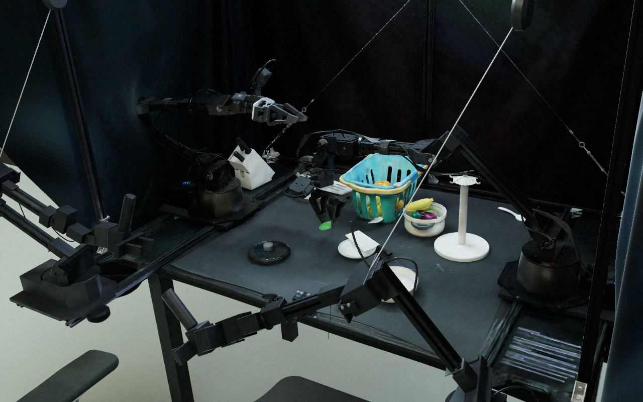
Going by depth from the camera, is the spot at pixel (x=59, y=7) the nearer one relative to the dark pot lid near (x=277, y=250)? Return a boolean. True
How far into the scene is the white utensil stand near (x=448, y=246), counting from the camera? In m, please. 1.59 m
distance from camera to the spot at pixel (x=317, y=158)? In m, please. 1.58 m
